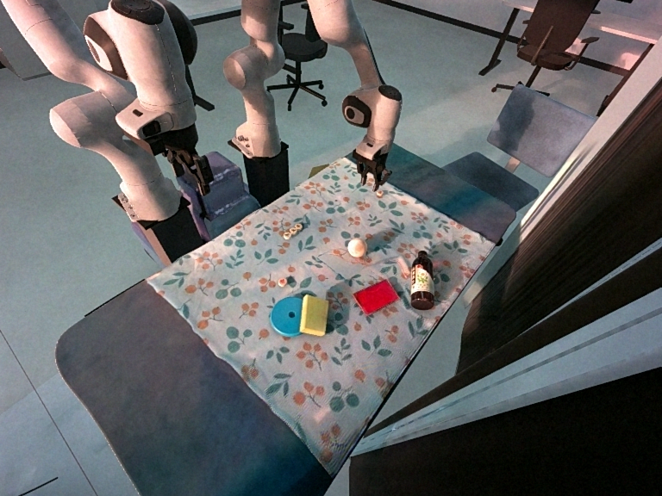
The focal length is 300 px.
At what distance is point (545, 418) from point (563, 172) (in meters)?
1.04

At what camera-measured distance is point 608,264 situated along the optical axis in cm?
67.2

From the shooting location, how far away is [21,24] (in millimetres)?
656

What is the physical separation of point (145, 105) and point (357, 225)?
27.87 inches

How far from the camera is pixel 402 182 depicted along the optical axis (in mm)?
1236

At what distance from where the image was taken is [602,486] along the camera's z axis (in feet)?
0.60

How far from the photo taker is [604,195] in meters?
0.75

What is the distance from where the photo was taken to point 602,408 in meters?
0.20

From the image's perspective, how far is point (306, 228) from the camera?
1.04m

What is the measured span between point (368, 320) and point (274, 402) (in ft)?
1.04

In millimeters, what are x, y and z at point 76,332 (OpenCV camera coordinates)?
(-646, 215, 758)

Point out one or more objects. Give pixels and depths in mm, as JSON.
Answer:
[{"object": "blue round disc", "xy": [287, 308], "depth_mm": 829}, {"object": "yellow sponge block", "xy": [316, 321], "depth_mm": 787}, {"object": "dark brown bottle", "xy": [424, 273], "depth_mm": 879}, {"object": "red box", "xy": [376, 292], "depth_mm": 886}]

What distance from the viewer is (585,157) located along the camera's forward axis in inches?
36.12

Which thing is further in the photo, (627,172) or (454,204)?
(454,204)

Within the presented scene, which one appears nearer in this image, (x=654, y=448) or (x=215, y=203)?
(x=654, y=448)

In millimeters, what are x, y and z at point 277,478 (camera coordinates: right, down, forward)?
(-108, 469, 608)

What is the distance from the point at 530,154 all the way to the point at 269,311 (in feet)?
5.55
